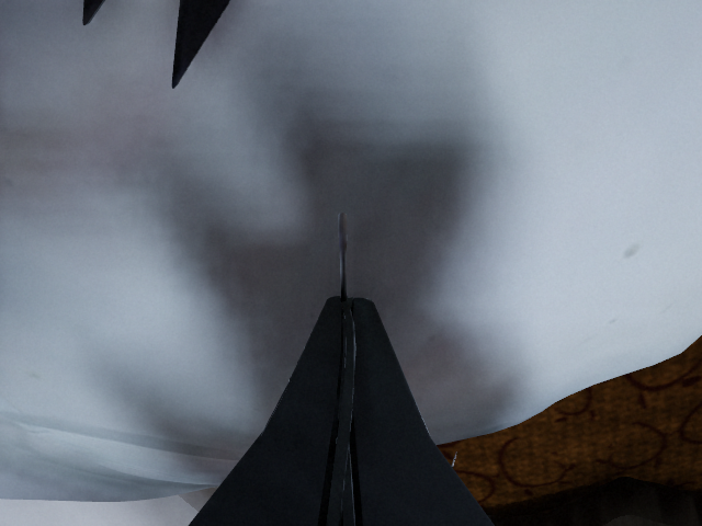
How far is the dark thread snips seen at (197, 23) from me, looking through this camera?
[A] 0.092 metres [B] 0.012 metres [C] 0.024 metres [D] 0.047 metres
[A] 0.092 metres
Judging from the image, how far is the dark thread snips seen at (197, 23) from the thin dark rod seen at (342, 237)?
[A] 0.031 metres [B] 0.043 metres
[B] 0.043 metres
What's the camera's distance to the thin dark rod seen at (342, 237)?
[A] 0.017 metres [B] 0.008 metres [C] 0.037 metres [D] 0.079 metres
[D] 0.079 metres
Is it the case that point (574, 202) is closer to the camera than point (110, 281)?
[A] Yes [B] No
[A] Yes
